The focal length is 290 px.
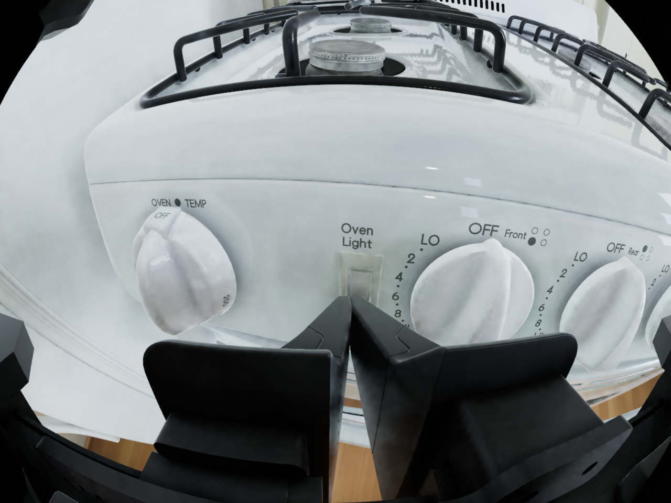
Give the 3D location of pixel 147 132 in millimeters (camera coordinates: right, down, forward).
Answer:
(-90, -57, 111)

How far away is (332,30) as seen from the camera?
34.4 centimetres

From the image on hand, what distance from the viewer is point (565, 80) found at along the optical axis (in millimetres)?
128

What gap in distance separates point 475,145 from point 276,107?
0.240 feet

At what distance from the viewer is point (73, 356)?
19.2cm

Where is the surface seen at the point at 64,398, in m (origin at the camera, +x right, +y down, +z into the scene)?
(-0.265, 0.144, 0.171)

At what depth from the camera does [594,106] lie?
102 mm

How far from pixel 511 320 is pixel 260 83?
0.147 m

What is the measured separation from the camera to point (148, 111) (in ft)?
0.385

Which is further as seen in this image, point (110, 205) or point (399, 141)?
point (110, 205)

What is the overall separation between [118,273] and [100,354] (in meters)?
0.161

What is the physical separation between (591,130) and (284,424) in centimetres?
14.4

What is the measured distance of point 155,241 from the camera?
104 millimetres

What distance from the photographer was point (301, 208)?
0.366ft

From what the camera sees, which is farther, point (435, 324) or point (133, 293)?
point (133, 293)

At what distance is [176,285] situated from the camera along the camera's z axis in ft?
0.366

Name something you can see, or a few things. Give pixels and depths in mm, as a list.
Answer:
- stove knob (595,329): 89 mm
- burner grate (273,15): 142 mm
- oven knob (162,253): 105 mm
